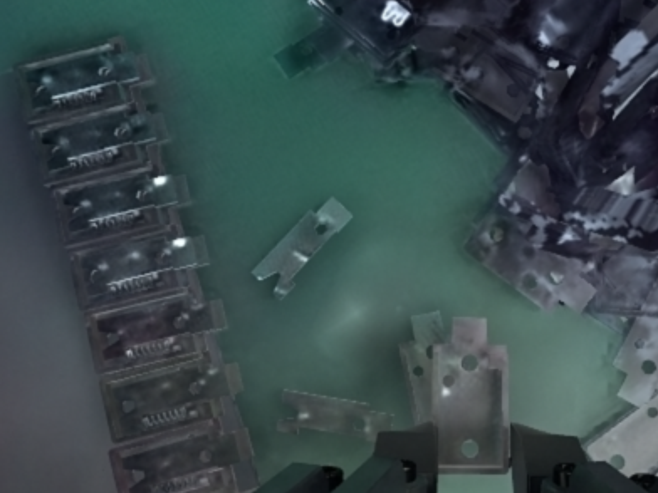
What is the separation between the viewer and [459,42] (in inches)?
10.60

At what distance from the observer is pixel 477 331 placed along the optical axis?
230 mm

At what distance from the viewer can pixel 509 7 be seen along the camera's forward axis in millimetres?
259

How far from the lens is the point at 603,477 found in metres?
0.14

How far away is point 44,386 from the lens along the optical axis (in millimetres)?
277

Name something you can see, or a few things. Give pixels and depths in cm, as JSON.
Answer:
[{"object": "housing", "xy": [128, 265], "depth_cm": 27.0}, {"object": "notched bar", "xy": [292, 242], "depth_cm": 27.0}]

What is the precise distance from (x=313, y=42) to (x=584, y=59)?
0.08 meters

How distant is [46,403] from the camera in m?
0.28

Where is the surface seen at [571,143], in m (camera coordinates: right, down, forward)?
(0.068, -0.029, 0.255)

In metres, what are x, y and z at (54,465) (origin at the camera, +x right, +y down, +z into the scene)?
(-0.078, 0.063, 0.274)

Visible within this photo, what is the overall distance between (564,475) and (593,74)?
0.13 metres

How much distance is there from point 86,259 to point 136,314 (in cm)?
2.2

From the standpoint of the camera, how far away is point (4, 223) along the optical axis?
0.28 metres

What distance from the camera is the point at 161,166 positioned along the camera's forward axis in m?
0.28
